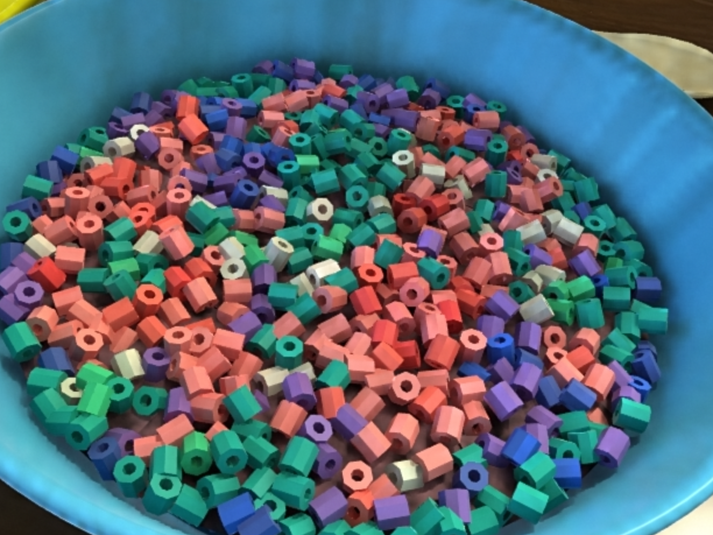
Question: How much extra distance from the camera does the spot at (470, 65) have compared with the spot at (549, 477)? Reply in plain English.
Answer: Seen from the camera, the spot at (470, 65) lies further off than the spot at (549, 477) by about 8.4 cm.

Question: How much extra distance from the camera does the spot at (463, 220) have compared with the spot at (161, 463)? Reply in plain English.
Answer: Seen from the camera, the spot at (463, 220) lies further off than the spot at (161, 463) by about 4.9 cm.

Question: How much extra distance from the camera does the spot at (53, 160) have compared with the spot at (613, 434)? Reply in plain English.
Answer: Seen from the camera, the spot at (53, 160) lies further off than the spot at (613, 434) by about 3.8 cm.

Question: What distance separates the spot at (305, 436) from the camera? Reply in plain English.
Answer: The distance from the camera to the spot at (305, 436) is 14.7 cm.

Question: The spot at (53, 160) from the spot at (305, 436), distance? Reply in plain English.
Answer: The segment joining the spot at (53, 160) and the spot at (305, 436) has a length of 9.3 cm.

